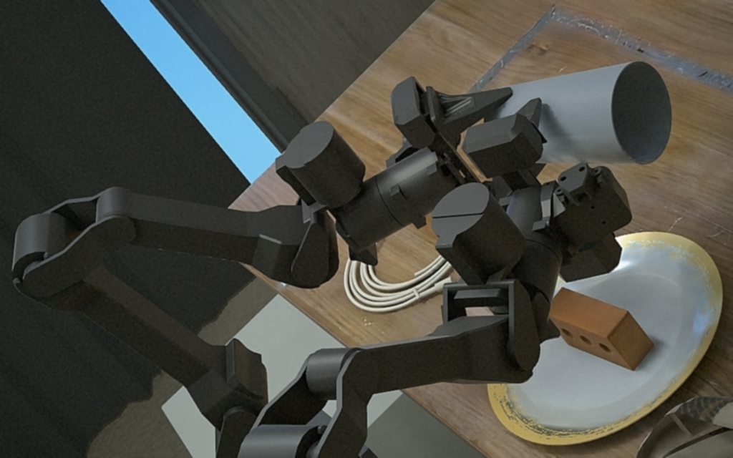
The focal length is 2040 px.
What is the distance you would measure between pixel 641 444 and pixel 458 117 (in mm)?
337

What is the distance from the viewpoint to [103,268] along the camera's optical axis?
1973 mm

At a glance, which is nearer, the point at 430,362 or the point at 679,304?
the point at 430,362

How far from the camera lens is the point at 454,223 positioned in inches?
65.56

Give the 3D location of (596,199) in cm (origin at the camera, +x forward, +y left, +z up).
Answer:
(172.3, -19.5, 2.5)

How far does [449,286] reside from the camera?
1705 millimetres

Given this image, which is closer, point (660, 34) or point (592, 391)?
point (592, 391)

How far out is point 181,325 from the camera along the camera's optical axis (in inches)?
79.77

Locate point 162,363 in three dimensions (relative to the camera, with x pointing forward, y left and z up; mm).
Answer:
(2010, 201, -133)

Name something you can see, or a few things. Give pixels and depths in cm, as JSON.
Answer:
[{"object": "white coiled cord", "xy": [401, 298], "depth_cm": 221.2}, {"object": "orange brick block", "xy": [630, 344], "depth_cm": 192.3}]

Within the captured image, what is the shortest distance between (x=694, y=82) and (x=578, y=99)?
0.422 metres

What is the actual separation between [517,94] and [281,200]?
2.270 ft

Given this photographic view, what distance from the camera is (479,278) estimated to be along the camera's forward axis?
5.486 ft

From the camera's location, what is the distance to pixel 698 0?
7.457 feet

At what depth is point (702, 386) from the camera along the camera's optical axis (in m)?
1.872

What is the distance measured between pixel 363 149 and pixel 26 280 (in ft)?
2.161

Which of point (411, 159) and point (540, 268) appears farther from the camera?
point (411, 159)

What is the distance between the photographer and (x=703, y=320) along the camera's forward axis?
1.916 m
